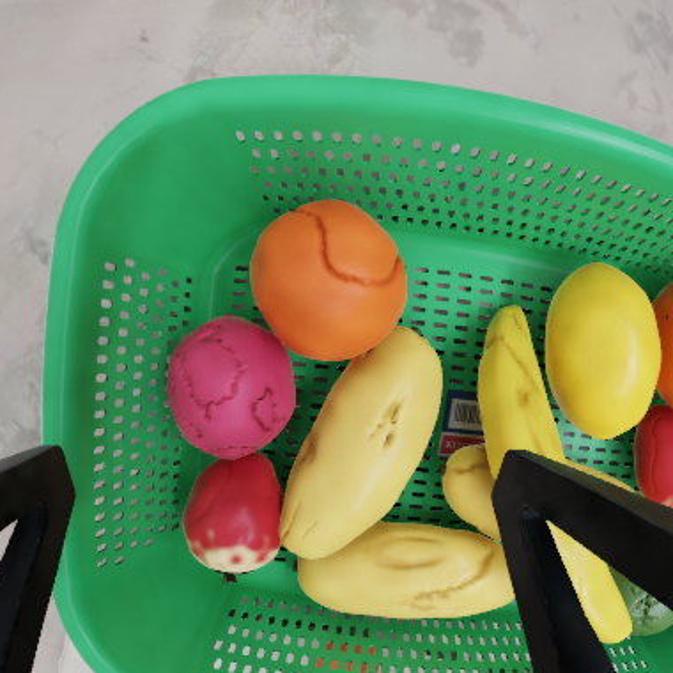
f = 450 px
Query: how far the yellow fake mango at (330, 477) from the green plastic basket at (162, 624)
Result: about 11.2 cm
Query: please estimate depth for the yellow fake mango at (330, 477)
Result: about 18.7 cm
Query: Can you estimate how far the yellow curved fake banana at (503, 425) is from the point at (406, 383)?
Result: about 4.6 cm
